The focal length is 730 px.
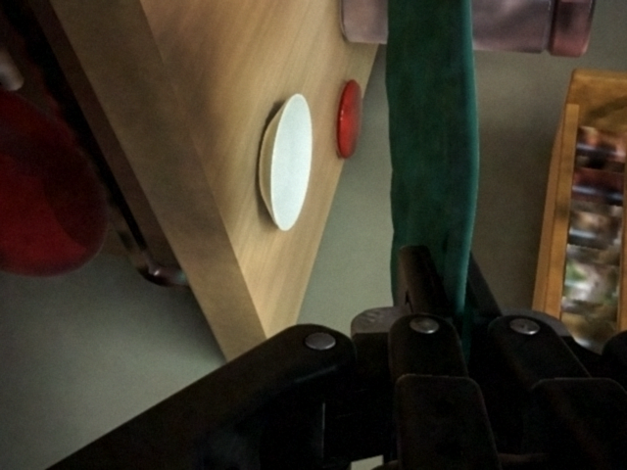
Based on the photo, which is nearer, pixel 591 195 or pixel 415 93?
pixel 415 93

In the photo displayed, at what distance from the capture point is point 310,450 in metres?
0.120

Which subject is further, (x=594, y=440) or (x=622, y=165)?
(x=622, y=165)

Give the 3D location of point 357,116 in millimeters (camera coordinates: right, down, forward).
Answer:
(42, -115, 703)

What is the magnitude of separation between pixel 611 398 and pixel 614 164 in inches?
21.43

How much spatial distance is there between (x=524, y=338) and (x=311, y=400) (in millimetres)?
37

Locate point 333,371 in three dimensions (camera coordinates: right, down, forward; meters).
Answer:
(0.003, 0.021, 0.113)

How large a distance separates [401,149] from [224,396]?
0.120 metres

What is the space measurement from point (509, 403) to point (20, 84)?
0.290 meters

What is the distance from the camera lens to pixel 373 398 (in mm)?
118

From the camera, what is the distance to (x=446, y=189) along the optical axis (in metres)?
0.146

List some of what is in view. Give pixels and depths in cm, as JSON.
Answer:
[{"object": "red lid", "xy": [346, 113], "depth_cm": 66.1}, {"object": "white dish", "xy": [286, 175], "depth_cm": 52.4}]

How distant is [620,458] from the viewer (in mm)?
86

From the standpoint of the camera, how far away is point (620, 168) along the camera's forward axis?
595 millimetres

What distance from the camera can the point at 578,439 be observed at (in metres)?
0.090

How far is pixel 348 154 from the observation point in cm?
68.9

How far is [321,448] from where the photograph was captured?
0.119 metres

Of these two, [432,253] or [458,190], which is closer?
[458,190]
